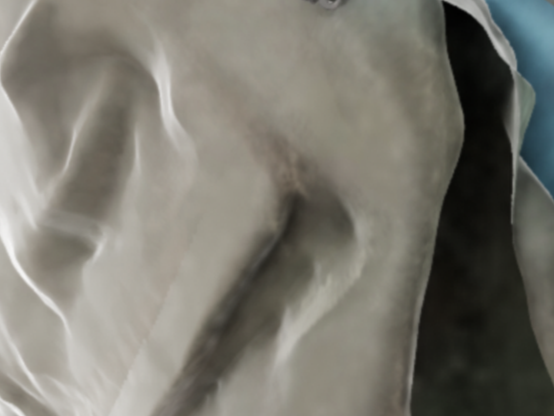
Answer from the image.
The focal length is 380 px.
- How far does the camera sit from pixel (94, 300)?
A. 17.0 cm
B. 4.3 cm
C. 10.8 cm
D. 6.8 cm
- A
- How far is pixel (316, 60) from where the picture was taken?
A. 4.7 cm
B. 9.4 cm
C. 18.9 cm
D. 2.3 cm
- B
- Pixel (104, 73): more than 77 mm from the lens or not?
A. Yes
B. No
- A
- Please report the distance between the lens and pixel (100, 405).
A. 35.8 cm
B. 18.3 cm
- B
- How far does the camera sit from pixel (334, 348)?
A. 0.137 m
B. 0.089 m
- B
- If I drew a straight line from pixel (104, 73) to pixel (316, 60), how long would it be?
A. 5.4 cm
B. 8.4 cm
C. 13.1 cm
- B
